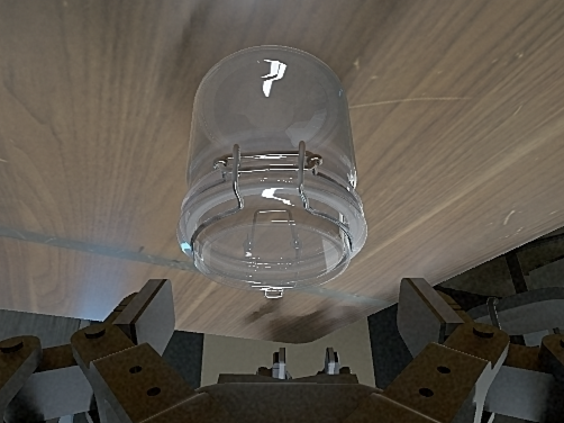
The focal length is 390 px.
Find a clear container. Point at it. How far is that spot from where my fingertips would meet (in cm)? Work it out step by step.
Where the fingertips would meet: at (285, 296), depth ≈ 15.3 cm
Clear container: at (282, 173), depth ≈ 13.6 cm
Ahead = object depth - fingertip depth = 13.6 - 15.3 = -1.7 cm
Right of the fingertips ≈ -0.1 cm
Down from the fingertips ≈ -4.4 cm
Straight-line distance = √(ahead² + right² + down²) = √((-1.7)² + (-0.1)² + (-4.4)²) = 4.7 cm
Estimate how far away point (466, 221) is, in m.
0.31
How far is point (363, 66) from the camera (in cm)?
18.3
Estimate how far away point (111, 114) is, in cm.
20.8
